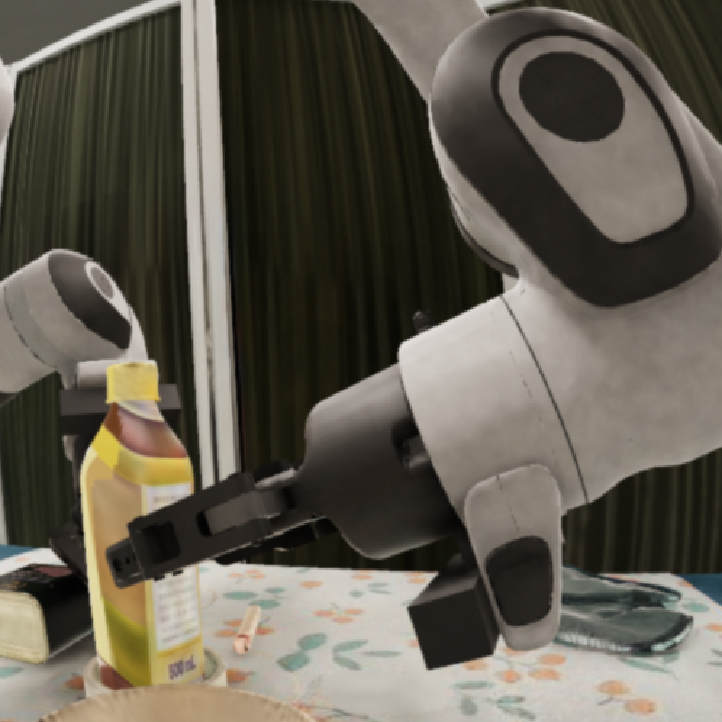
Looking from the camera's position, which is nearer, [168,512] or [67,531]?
[168,512]

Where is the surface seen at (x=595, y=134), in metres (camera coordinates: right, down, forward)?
(0.072, -0.071, 0.137)

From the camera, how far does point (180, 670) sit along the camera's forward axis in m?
0.244

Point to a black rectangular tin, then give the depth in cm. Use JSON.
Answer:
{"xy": [35, 632], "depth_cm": 27.0}

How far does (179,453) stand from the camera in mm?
276

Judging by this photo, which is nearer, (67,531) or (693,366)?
(693,366)

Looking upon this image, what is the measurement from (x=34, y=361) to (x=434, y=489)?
1.124 feet

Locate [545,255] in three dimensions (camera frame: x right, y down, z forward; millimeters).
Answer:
(59, -35, 156)

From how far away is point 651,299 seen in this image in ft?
0.492

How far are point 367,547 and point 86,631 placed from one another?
284 mm

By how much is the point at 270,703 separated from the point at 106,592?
5.26 inches

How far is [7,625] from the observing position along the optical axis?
273mm

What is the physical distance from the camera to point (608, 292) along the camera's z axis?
5.85 inches

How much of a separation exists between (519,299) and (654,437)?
0.218 feet

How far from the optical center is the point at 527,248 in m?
0.161

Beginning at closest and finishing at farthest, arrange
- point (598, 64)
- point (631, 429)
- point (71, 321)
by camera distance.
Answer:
1. point (598, 64)
2. point (631, 429)
3. point (71, 321)

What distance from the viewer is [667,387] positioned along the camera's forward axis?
0.490 feet

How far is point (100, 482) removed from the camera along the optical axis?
24.7 cm
